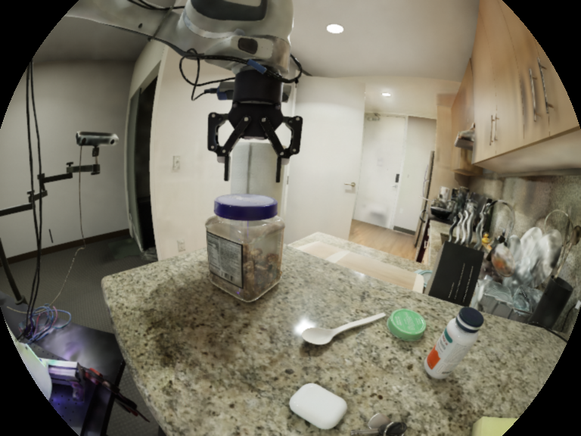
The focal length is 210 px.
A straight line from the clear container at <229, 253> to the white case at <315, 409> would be 26.0 cm long.
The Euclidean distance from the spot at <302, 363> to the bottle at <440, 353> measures 18.9 cm.
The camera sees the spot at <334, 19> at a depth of 113.2 cm.
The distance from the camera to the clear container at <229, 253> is 33.2 cm.
